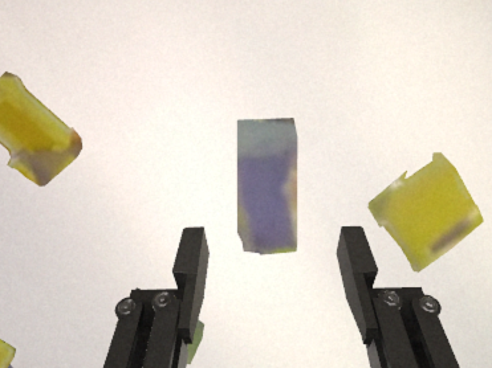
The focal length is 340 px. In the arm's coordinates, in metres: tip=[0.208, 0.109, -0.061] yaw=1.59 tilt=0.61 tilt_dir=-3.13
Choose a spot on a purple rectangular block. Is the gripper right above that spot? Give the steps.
Purple rectangular block: pixel (277, 154)
Where the gripper would land: (270, 233)
Offset right in the picture: about 0.003 m
Offset up in the picture: about 0.033 m
Picture right, in the arm's axes = (cos(yaw), sin(yaw)) = (cos(1.59), sin(1.59)) = (-0.019, 1.000)
Picture up, in the arm's axes = (-sin(yaw), cos(yaw)) = (-1.000, -0.019)
Move = offset right * picture right + offset up * picture up = 0.003 * (-0.019, 1.000) + 0.033 * (-1.000, -0.019) = (-0.033, 0.002) m
Goal = tip + move = (0.208, 0.109) + (-0.033, 0.002) = (0.175, 0.111) m
Distance to move = sqrt((-0.033)^2 + 0.002^2) = 0.033 m
Lined up (within 0.02 m)? 0.033 >= 0.02, so no
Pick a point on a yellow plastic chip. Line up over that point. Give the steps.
Yellow plastic chip: pixel (421, 229)
Where the gripper would land: (270, 233)
Offset right in the picture: about 0.063 m
Offset up in the picture: about 0.002 m
Picture right, in the arm's axes = (cos(yaw), sin(yaw)) = (cos(1.59), sin(1.59)) = (-0.019, 1.000)
Picture up, in the arm's axes = (-sin(yaw), cos(yaw)) = (-1.000, -0.019)
Move = offset right * picture right + offset up * picture up = 0.063 * (-0.019, 1.000) + 0.002 * (-1.000, -0.019) = (-0.003, 0.063) m
Goal = tip + move = (0.208, 0.109) + (-0.003, 0.063) = (0.205, 0.172) m
Distance to move = sqrt((-0.003)^2 + 0.063^2) = 0.063 m
Lined up already (within 0.02 m)? 0.063 >= 0.02, so no
